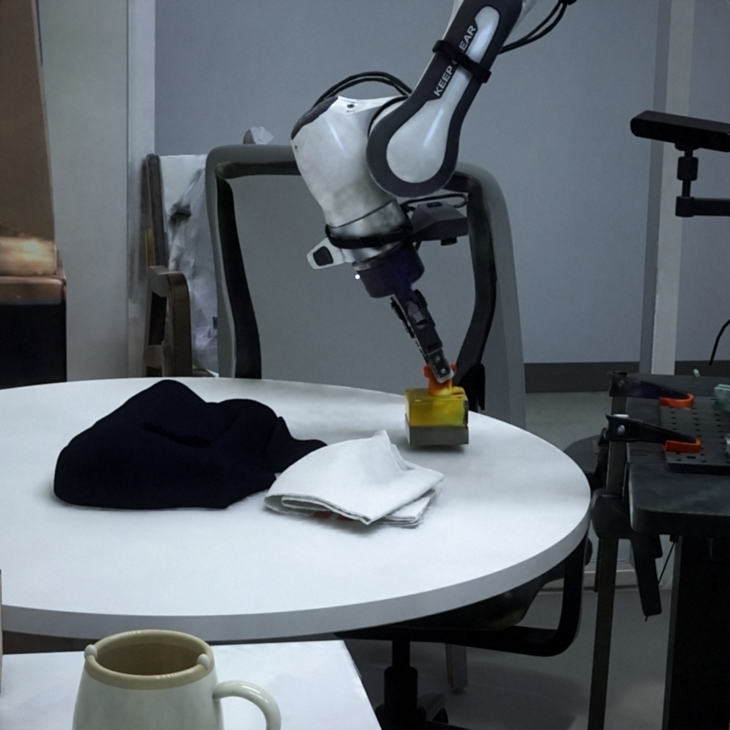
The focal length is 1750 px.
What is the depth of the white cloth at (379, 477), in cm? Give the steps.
Actual size ≈ 15.9 cm
Endpoints: (290, 466), (437, 485)
Size in the image = √((437 - 290)² + (485 - 466)²) = 148 px
Distance = focal length · actual size / size in the image = 1750 · 15.9 / 148 = 188.0 cm
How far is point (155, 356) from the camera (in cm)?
315.6
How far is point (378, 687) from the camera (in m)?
3.256
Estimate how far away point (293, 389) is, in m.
2.388
